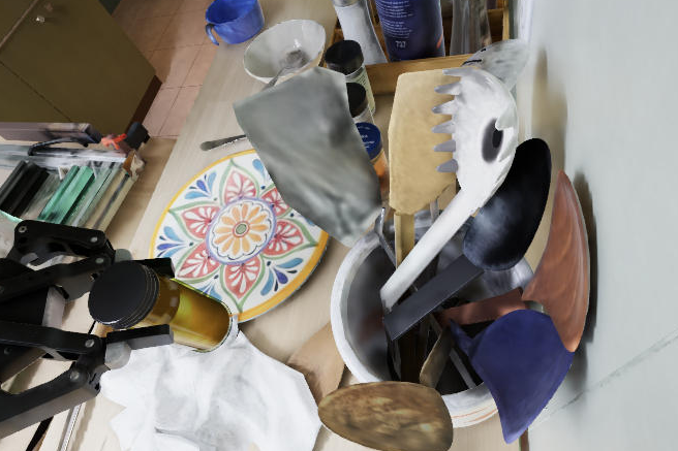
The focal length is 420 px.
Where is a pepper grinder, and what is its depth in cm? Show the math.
Pixel: (472, 11)
Edges: (452, 11), (487, 11)
Size in the image = 487 − 452 = 35 px
Actual size ≈ 4.6 cm
Depth = focal length × actual size / size in the image = 420 × 4.6 / 35 = 55.2 cm
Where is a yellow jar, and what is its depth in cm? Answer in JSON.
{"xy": [198, 321], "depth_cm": 31.4}
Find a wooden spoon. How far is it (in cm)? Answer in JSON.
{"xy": [376, 422], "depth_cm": 18.7}
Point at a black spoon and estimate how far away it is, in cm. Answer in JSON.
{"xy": [485, 240], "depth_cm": 26.5}
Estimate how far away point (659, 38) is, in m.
0.096
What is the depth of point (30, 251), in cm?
29.3
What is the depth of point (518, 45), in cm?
28.0
